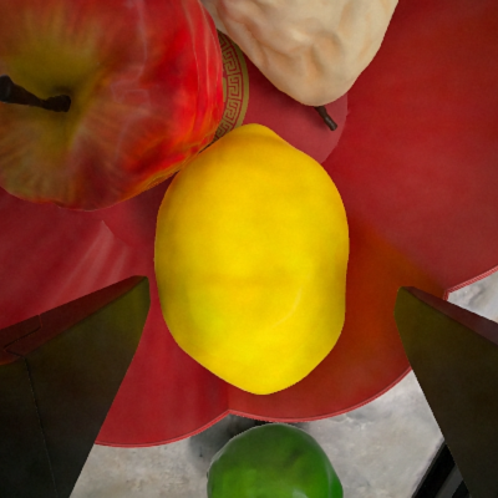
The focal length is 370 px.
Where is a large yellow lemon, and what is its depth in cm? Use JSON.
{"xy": [280, 248], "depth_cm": 9.8}
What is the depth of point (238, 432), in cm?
20.6
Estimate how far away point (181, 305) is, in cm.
10.2
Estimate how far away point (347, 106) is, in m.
0.14
